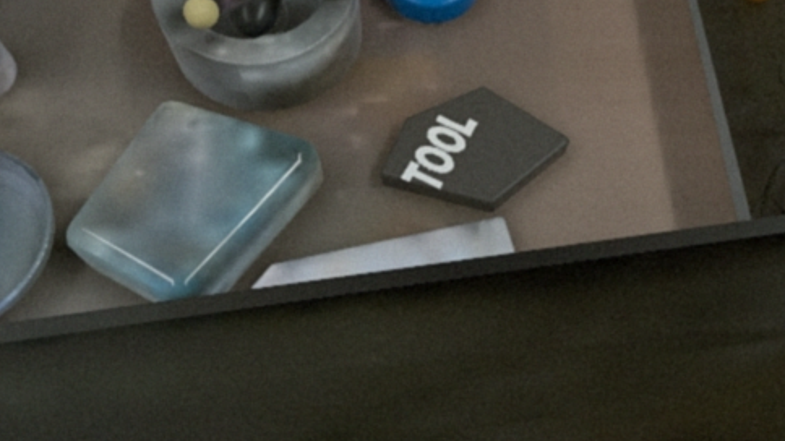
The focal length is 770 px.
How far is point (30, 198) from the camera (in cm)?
39.2
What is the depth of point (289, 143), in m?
0.383
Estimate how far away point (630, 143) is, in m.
0.449
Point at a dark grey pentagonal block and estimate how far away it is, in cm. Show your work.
Location: (451, 162)
Opposite edges: (405, 118), (522, 188)
Span in the image = sqrt((522 - 405)^2 + (188 - 118)^2) = 136 px
Physical span: about 7.5 cm
Depth = focal length * physical span / span in the image = 770 * 7.5 / 136 = 42.5 cm
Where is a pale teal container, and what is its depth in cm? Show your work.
Location: (166, 234)
Opposite edges: (131, 290), (254, 125)
Span in the image = sqrt((254 - 131)^2 + (290 - 125)^2) = 206 px
Physical span: about 9.6 cm
Depth = focal length * physical span / span in the image = 770 * 9.6 / 206 = 35.9 cm
